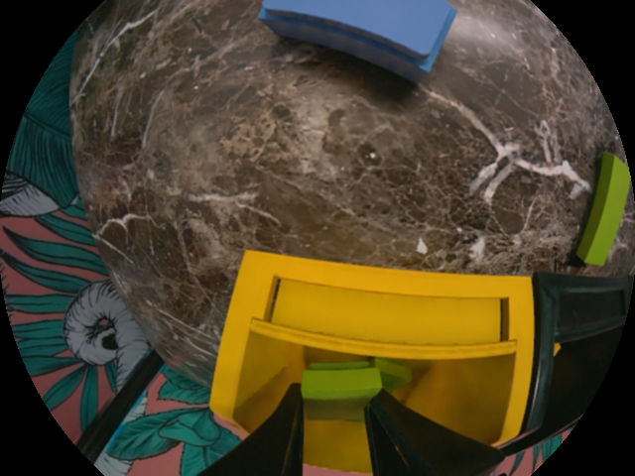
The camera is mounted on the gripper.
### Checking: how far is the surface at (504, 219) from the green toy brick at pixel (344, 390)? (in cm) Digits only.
10.3

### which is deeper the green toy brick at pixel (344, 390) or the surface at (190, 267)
surface at (190, 267)

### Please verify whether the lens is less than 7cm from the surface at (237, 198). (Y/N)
N

